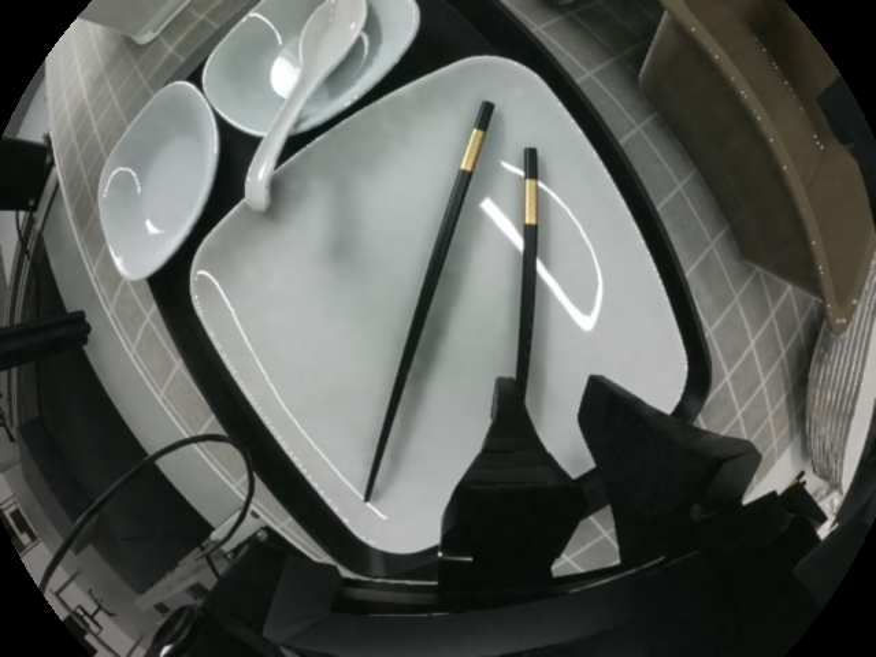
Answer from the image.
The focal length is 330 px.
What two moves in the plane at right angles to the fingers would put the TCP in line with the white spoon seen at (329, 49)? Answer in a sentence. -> The move is 4.3 inches to the left and 6.8 inches up.
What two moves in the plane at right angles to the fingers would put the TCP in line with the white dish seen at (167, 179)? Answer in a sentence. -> The move is 9.3 inches to the left and 4.2 inches up.
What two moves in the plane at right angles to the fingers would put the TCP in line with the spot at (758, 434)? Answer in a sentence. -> The move is 10.3 inches to the right and 3.9 inches down.
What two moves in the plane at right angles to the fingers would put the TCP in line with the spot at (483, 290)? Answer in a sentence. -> The move is 0.8 inches to the left and 0.9 inches up.
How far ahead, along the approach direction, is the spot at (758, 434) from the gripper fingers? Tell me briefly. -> Roughly 1.6 inches ahead of the tips.
